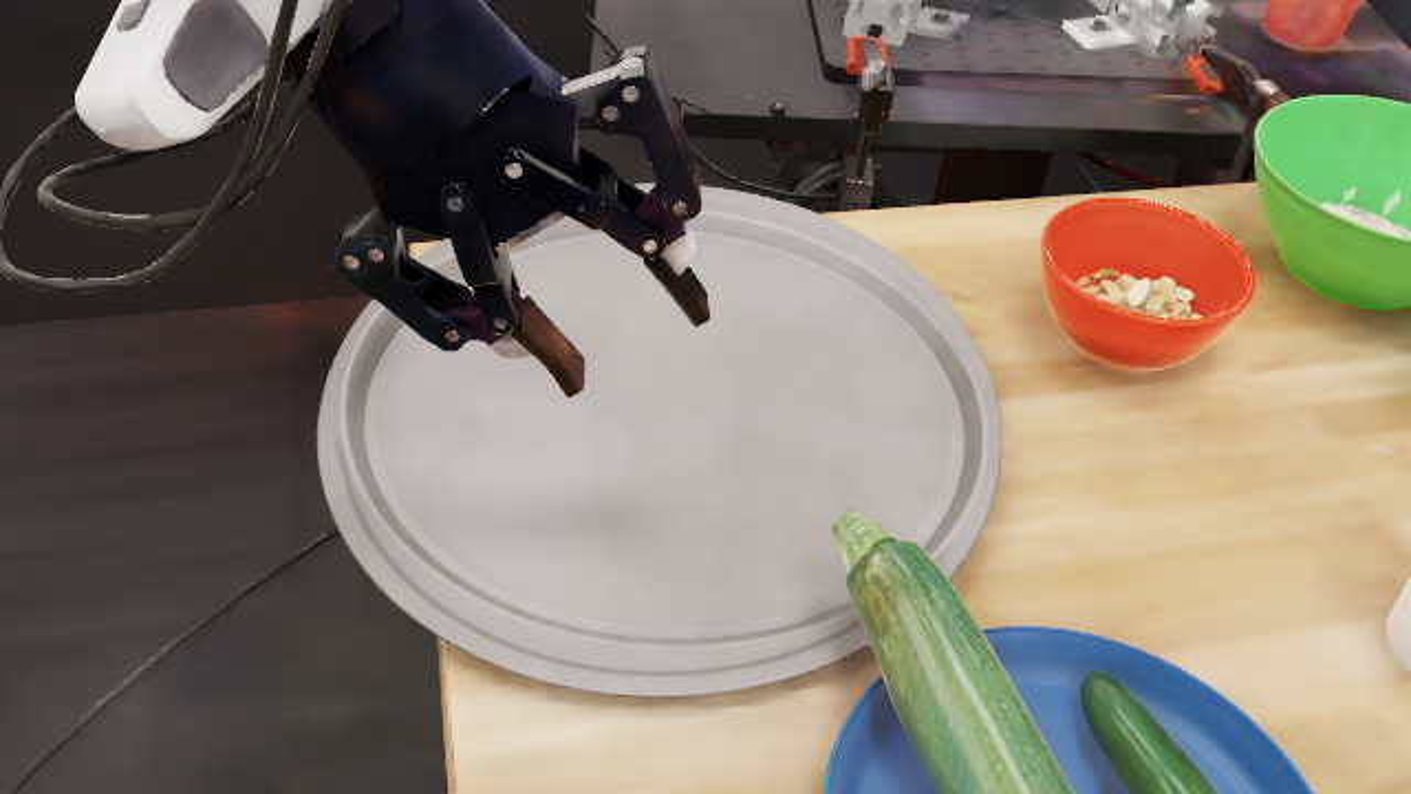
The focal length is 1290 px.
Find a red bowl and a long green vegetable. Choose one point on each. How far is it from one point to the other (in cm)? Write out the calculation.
Red bowl: pixel (1187, 241), depth ≈ 70.0 cm
Long green vegetable: pixel (922, 605), depth ≈ 47.6 cm
Offset across the image ≈ 24.4 cm
Depth offset = 70.0 − 47.6 = 22.4 cm
Total distance = √(offset across the image² + depth offset²) = √(24.4² + 22.4²) = 33.1 cm
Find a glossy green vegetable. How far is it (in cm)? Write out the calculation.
Location: (1107, 713)
Edge pixels: (1111, 768), (1161, 725)
Size in pixels = √((1161 − 1111)² + (768 − 725)²) = 66 px
True size ≈ 2.5 cm
Distance from the camera = focal length × true size / size in pixels = 1290 × 2.5 / 66 = 48.9 cm
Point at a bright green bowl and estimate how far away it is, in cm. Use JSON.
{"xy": [1288, 155], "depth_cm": 77.8}
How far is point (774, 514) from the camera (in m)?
0.59
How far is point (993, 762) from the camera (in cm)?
44.3
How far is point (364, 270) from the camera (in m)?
0.47
